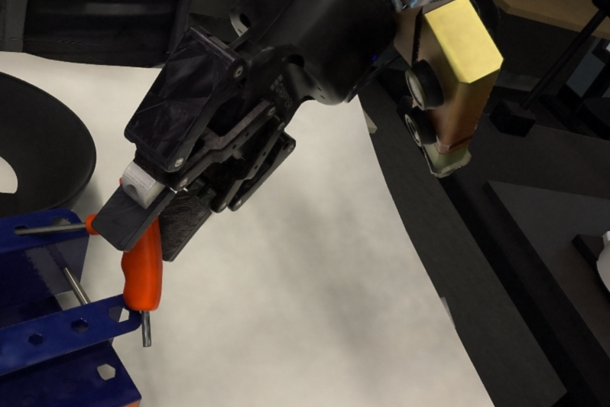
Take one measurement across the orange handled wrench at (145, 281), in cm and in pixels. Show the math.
Real size ~ 1.9 cm
Opposite edges: (124, 283), (161, 280)
Apparent size = sqrt((161 - 124)**2 + (283 - 280)**2) = 37 px
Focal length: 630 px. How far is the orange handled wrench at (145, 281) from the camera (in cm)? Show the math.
Depth = focal length * real size / apparent size = 630 * 1.9 / 37 = 32.4 cm
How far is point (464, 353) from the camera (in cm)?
53.2
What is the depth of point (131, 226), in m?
0.29
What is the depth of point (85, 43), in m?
1.47
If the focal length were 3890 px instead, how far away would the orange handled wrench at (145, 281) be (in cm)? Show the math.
Depth = focal length * real size / apparent size = 3890 * 1.9 / 37 = 199.8 cm
